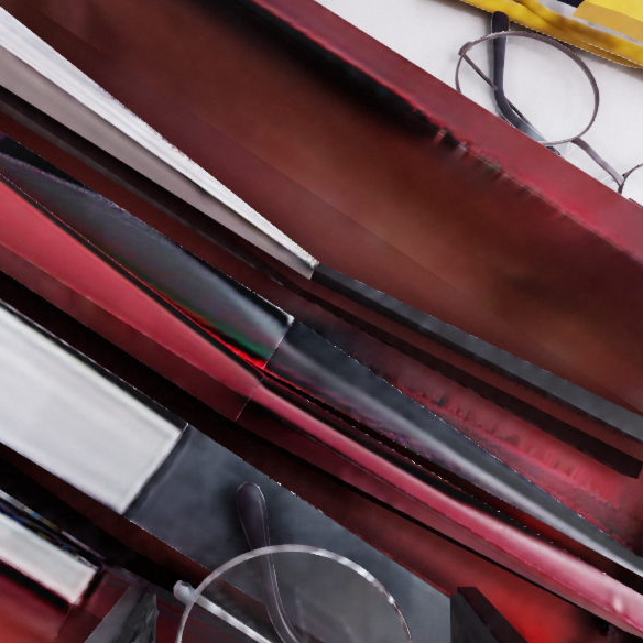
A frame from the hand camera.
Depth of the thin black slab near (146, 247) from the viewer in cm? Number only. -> 11.2
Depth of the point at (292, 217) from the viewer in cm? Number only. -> 13.2
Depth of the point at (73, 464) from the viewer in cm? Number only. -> 8.1
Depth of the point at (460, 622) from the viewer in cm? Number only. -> 7.4
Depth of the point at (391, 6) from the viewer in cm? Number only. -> 16.0
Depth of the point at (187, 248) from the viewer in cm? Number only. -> 12.7
